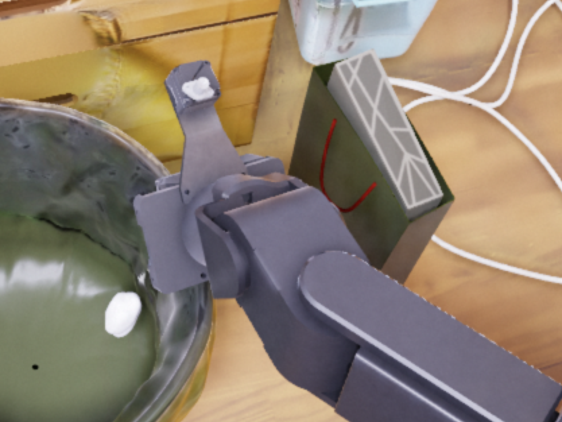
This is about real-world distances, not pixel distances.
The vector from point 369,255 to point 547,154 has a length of 29.3 cm.
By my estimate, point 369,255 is 103.2 cm from the camera.
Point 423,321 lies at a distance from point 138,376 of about 39.5 cm.
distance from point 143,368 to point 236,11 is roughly 30.2 cm
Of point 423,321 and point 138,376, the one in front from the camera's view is point 423,321.
